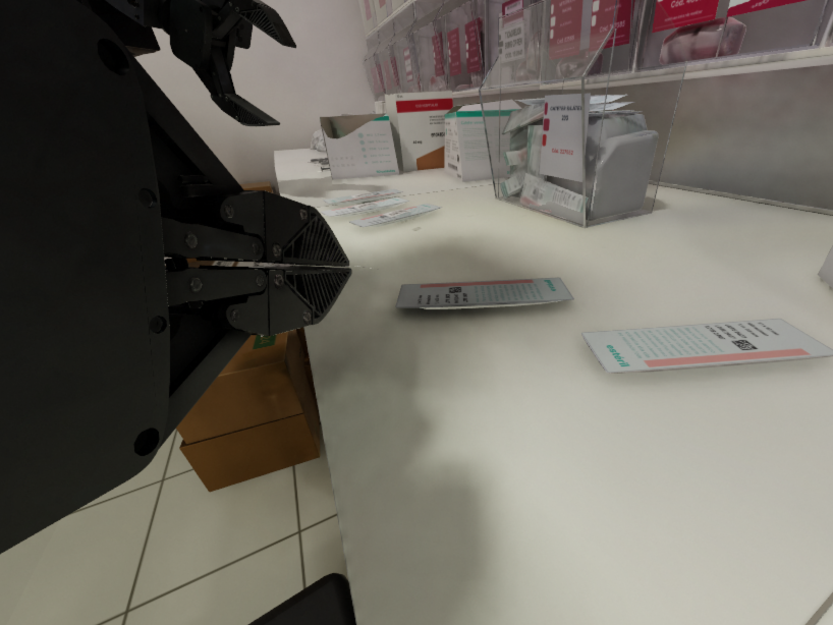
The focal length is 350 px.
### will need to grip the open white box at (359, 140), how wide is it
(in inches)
about 5.6 inches

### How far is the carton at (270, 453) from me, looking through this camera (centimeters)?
about 132.9 centimeters

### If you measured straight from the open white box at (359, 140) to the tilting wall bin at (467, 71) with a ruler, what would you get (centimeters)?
about 31.6 centimeters

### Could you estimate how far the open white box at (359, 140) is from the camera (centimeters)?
about 73.8 centimeters

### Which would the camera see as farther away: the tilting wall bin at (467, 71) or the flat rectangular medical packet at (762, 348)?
the tilting wall bin

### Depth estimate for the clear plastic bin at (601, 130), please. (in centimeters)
about 35.4 centimeters

